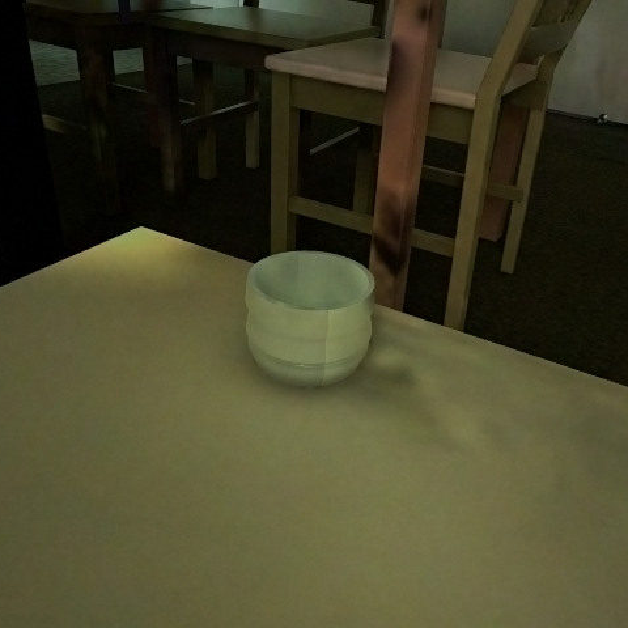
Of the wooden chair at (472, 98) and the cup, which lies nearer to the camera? the cup
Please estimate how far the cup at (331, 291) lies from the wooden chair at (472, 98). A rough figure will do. approximately 28 inches
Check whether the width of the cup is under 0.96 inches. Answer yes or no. no
